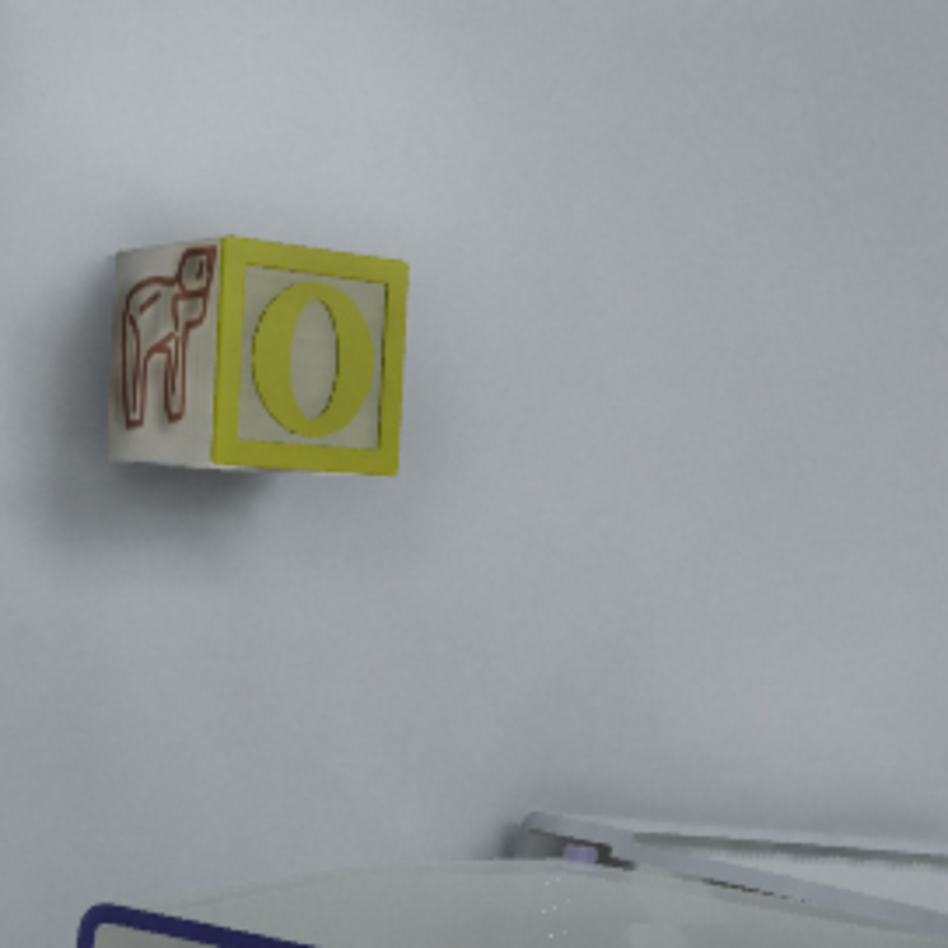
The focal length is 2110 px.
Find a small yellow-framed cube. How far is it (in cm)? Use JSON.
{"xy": [246, 337], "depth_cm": 27.1}
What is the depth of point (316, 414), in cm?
27.9
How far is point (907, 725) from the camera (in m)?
0.400
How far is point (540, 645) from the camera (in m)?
0.343
